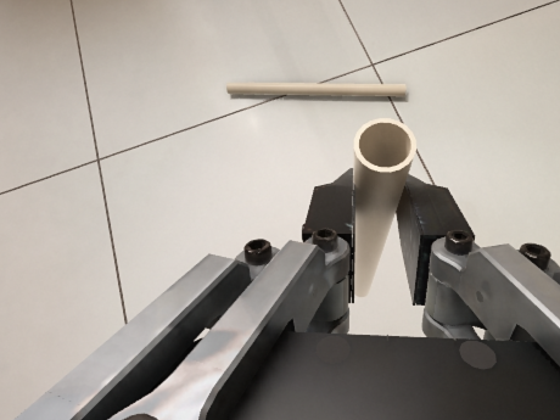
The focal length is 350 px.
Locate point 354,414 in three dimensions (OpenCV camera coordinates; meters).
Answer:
(0.009, 0.023, 0.039)

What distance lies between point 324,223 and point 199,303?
0.04m

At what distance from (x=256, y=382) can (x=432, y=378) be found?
0.072 ft

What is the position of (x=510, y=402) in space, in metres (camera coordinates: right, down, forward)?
(0.027, 0.022, 0.037)

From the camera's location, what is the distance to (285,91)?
19.16 inches

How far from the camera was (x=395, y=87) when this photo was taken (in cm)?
45.0

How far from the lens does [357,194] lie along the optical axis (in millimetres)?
104

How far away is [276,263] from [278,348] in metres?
0.01

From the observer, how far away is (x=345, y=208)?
8.7cm

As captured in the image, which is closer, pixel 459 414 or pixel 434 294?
pixel 459 414

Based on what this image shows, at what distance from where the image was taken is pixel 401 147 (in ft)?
0.30

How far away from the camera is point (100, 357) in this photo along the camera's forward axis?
0.04 metres

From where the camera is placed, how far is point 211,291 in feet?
0.17

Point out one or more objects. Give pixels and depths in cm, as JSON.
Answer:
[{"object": "beige pole", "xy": [399, 91], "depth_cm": 45.0}]

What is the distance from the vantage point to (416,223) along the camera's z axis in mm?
77

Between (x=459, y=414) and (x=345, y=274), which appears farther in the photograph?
(x=345, y=274)

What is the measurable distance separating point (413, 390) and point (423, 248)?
1.57 inches
